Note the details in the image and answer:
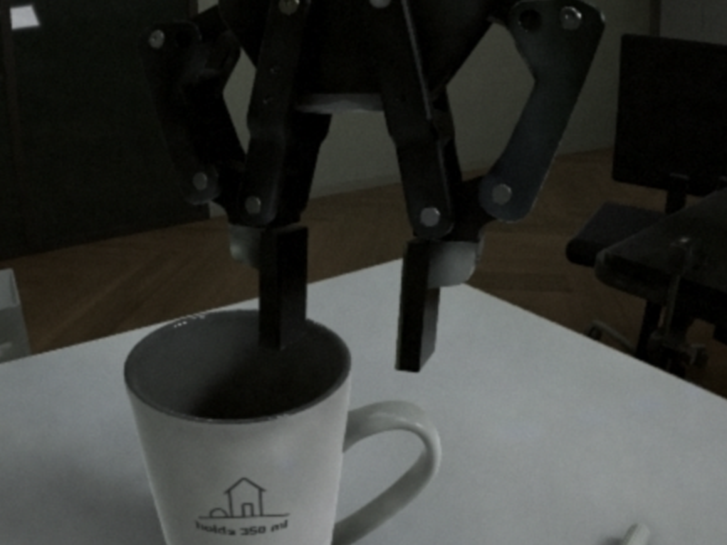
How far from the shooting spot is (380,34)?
0.479 feet

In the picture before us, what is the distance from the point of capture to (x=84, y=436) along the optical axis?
36.1 cm

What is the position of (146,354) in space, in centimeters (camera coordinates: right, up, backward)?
(-8.4, -3.3, -22.9)

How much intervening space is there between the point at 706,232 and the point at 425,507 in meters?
0.513

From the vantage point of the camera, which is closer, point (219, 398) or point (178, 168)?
point (178, 168)

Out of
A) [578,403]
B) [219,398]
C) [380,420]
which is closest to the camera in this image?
[380,420]

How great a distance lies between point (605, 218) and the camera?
1632 millimetres

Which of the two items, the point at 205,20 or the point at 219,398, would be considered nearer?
the point at 205,20

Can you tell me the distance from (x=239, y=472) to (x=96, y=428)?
22.8 cm

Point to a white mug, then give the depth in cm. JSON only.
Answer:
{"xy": [237, 524], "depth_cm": 20.2}

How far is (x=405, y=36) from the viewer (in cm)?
14.4

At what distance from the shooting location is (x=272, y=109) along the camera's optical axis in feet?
0.520

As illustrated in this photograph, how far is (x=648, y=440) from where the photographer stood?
1.236 feet

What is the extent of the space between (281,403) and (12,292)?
3.533ft

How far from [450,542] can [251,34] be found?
0.261 m

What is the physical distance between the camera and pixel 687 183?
5.376 feet

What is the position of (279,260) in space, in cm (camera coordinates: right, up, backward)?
(-2.4, 0.3, -17.5)

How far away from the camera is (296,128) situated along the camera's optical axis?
16.7 cm
